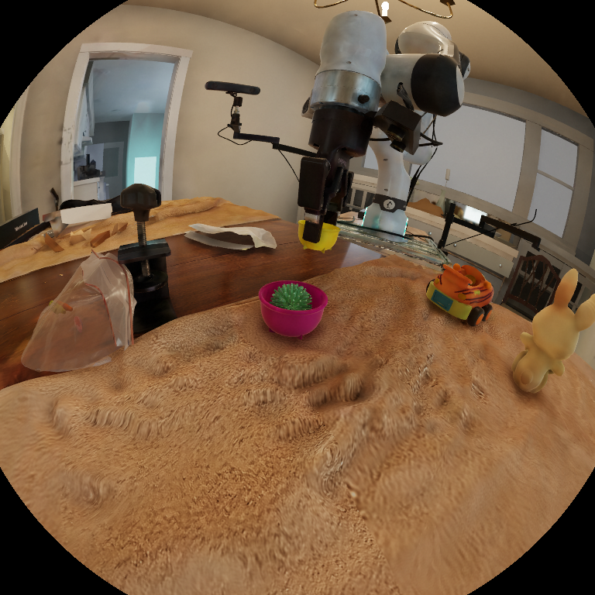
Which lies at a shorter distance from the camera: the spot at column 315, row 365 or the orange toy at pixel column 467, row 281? spot at column 315, row 365
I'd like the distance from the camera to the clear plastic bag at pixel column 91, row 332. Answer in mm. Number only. 127
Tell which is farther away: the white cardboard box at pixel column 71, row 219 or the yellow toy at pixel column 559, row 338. white cardboard box
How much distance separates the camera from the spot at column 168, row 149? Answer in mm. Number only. 1496
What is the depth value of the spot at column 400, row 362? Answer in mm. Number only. 174
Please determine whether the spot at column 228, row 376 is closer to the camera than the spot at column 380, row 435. no
